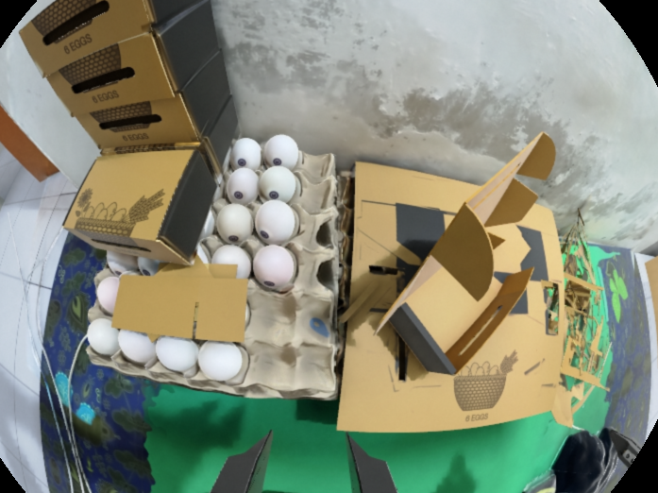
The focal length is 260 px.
The brown cardboard box near column 448, row 317 has a depth from the camera of twenty-nine centimetres.
The z-distance from the camera to the egg near column 216, row 355 is twenty centimetres.
The distance between the lens and the spot at column 369, row 215 is thirty-four centimetres.
From the viewpoint of this photo, the spot at column 296, row 359 is twenty-five centimetres away.
